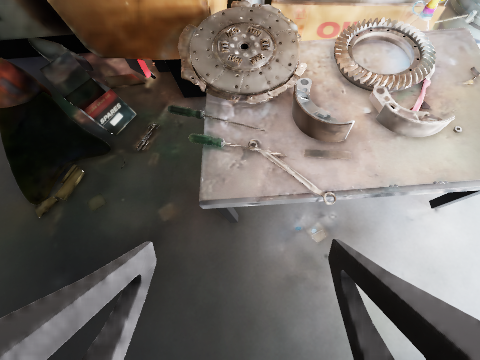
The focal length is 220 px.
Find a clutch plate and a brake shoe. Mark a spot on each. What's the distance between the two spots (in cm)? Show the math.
Clutch plate: pixel (256, 73), depth: about 58.1 cm
Brake shoe: pixel (319, 123), depth: about 51.7 cm
Difference in the image plane: about 21.3 cm
Depth difference = 58.1 - 51.7 = 6.4 cm
Distance = sqrt(difference in the image plane^2 + depth difference^2) = sqrt(21.3^2 + 6.4^2) = 22.2 cm
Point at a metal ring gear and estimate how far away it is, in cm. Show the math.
Position in the image: (404, 33)
Opposite edges: (334, 55), (435, 55)
Size in pixels = 435 - 334 = 101 px
Real size: about 27.8 cm
Depth = focal length * real size / size in pixels = 220 * 27.8 / 101 = 60.6 cm
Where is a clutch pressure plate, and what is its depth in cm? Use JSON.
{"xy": [183, 51], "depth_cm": 61.5}
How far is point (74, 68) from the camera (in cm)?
91.6
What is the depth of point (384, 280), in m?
0.071
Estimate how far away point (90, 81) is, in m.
0.959
